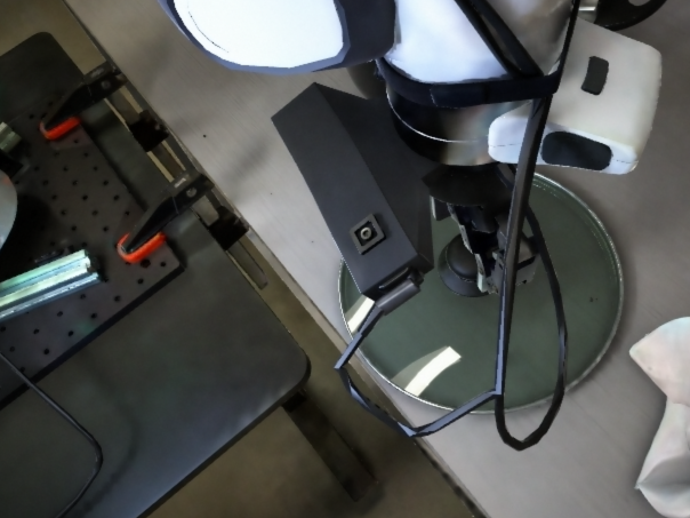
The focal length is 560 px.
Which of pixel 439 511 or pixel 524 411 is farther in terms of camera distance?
pixel 439 511

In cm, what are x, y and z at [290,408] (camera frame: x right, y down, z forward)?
(-12.7, 35.2, 131.1)

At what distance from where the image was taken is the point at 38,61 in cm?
69.9

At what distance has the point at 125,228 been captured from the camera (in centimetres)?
54.5

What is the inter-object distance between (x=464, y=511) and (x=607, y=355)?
0.926 meters

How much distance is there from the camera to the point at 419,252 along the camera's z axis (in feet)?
0.866

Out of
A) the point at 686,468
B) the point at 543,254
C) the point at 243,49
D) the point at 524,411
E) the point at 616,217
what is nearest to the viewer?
the point at 243,49

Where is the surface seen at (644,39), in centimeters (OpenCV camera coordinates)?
(32.1, -23.5, 59.9)

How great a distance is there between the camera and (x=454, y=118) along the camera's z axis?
252 millimetres

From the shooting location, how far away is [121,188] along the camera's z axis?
1.864ft

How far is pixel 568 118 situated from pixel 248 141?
1.470 feet

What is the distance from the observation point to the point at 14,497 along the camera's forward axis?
0.458 meters

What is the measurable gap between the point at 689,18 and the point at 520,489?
523mm

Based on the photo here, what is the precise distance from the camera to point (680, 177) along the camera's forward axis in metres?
0.520

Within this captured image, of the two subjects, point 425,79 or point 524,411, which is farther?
point 524,411

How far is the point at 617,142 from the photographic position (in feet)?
0.806

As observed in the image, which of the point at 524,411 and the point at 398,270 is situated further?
the point at 524,411

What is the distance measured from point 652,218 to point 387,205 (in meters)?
0.347

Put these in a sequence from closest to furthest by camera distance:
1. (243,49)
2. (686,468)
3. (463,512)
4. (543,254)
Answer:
(243,49), (543,254), (686,468), (463,512)

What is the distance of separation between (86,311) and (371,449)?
97.6cm

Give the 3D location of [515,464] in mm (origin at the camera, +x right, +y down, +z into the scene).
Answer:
(133, 161, 436)

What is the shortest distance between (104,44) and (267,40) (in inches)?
25.86

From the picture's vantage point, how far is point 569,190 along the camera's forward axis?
0.520 meters
